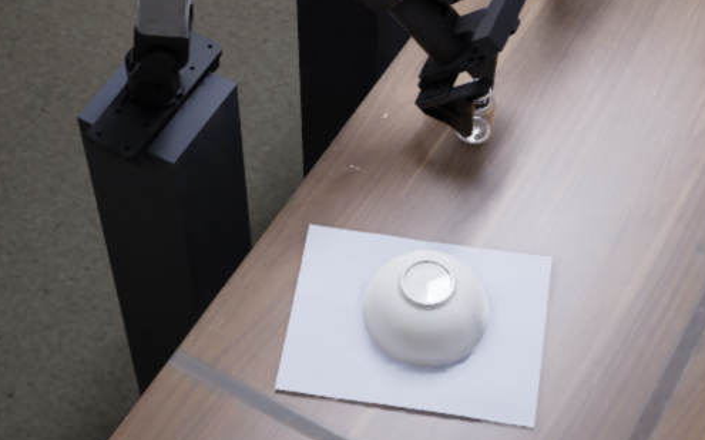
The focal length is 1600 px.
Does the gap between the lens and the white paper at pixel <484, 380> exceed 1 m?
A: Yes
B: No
A
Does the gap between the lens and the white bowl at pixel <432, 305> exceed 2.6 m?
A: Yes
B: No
B
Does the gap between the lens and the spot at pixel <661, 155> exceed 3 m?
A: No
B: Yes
A
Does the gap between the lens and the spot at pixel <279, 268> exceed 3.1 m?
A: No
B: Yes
A
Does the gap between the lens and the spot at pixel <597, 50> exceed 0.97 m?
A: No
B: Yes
B
